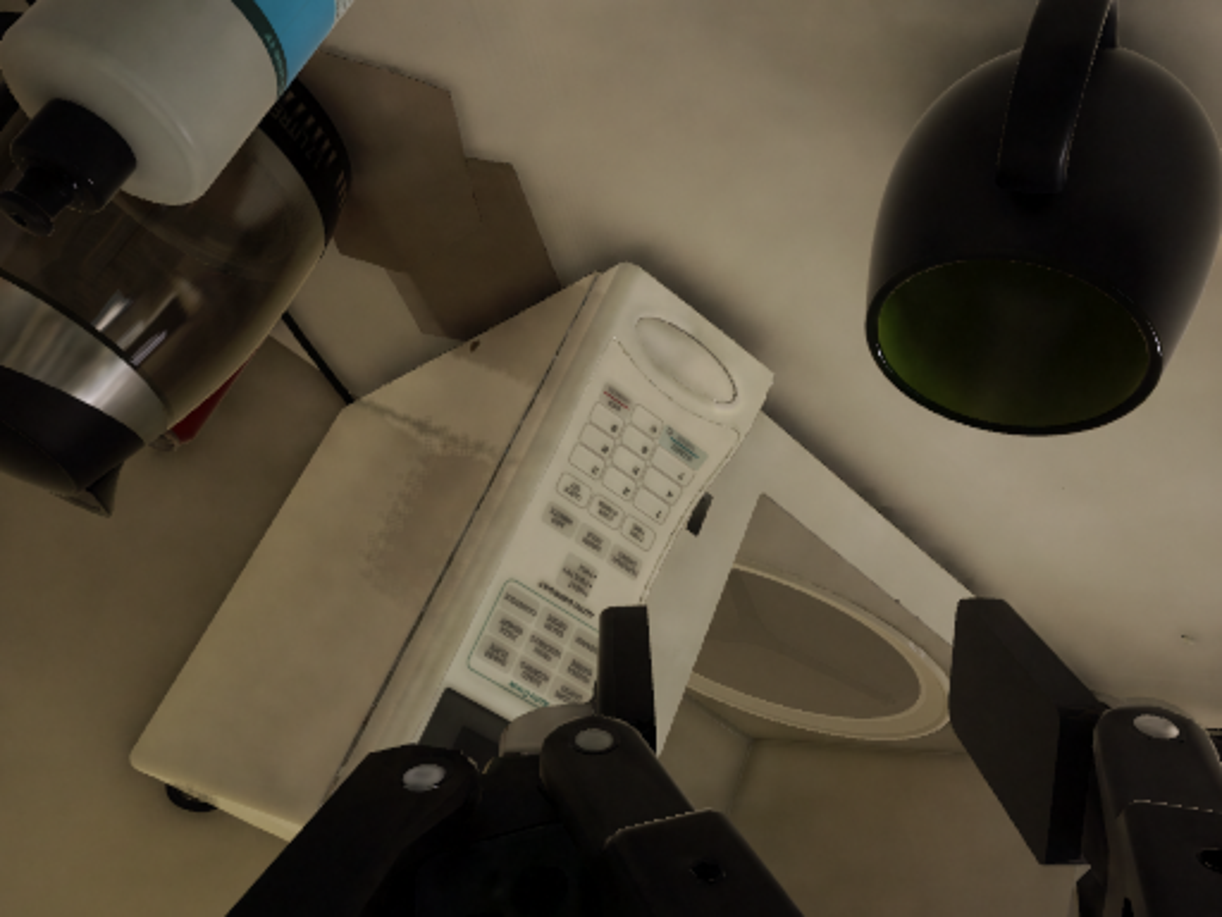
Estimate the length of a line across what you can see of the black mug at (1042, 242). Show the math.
True size ≈ 12.5 cm
Edges: (954, 419), (1137, 53)
Apparent size = √((1137 − 954)² + (419 − 53)²) = 409 px
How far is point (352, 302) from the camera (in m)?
0.699
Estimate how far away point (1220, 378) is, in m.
0.447
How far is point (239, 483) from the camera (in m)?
0.777
